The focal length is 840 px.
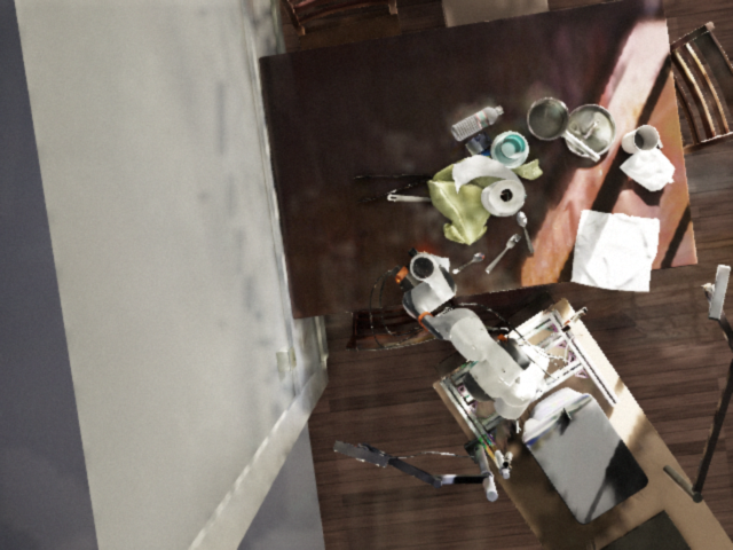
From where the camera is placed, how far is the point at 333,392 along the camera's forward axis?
3992mm

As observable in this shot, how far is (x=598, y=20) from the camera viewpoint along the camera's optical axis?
3091 millimetres

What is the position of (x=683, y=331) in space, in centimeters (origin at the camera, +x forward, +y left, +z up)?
(388.1, -145.6, -26.1)

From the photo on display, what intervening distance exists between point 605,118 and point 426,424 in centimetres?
165.7

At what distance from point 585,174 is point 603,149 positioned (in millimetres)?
110

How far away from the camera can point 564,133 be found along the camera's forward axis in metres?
3.05

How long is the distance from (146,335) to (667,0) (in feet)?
10.35

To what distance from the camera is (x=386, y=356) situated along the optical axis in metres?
3.97

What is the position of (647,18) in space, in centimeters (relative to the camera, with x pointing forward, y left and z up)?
(308.2, -102.7, 93.5)

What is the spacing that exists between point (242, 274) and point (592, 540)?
173.3 centimetres

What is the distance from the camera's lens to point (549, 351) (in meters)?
3.16

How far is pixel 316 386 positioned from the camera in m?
3.56

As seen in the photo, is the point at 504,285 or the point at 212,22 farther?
the point at 504,285

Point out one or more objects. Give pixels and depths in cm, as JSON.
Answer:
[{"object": "chair", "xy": [718, 61], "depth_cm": 291.8}, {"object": "steel saucepan", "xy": [550, 114], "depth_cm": 311.7}, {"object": "storage tub", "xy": [611, 474], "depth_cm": 293.0}, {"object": "white sheet", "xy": [617, 249], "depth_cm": 313.2}]

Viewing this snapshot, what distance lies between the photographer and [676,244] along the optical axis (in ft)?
10.25

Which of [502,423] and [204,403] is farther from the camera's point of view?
[502,423]

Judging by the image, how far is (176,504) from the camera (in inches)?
62.97

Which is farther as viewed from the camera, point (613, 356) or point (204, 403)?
point (613, 356)
